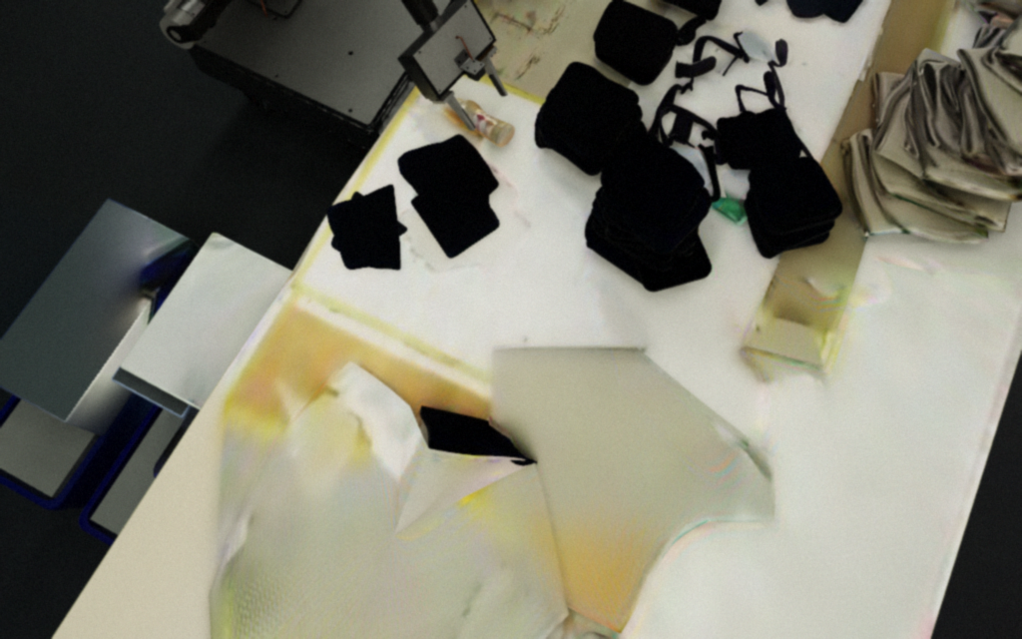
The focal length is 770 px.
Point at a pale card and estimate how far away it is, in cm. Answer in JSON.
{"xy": [588, 430], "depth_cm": 124.9}
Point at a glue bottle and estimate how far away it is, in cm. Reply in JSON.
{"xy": [503, 131], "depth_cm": 135.4}
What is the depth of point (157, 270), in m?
1.54
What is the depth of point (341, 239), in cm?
133.5
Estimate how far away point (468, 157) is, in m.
1.39
